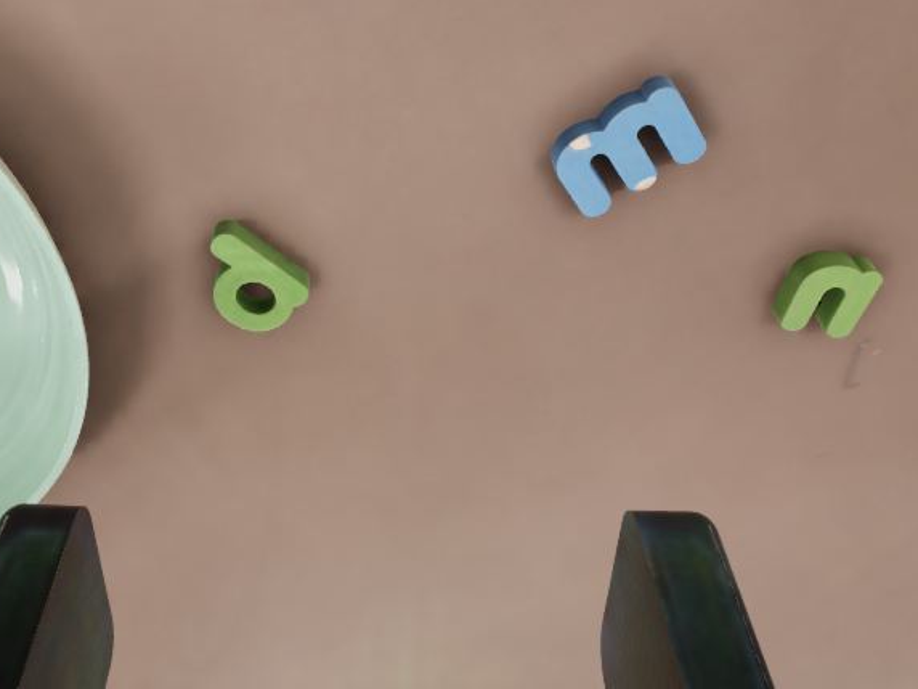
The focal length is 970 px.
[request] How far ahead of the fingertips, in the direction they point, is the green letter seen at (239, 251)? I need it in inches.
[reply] Still 6.5 in.
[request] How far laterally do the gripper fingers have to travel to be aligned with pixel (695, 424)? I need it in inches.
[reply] About 4.3 in right, I think.
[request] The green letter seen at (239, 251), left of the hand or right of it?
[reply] Left!
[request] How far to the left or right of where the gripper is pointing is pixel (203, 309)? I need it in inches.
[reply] 1.9 in left, more or less.
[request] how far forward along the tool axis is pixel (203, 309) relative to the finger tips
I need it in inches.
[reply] 6.8 in.
